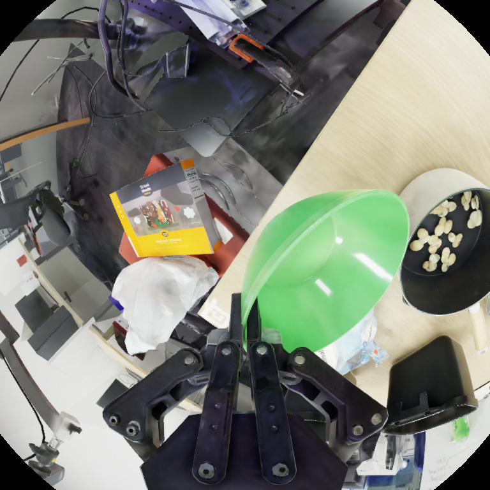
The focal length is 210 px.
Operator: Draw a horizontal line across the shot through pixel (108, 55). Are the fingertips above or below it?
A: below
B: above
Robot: A
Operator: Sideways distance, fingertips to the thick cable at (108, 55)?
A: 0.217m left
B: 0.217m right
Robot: A
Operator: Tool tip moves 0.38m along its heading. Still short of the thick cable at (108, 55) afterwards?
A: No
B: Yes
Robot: A
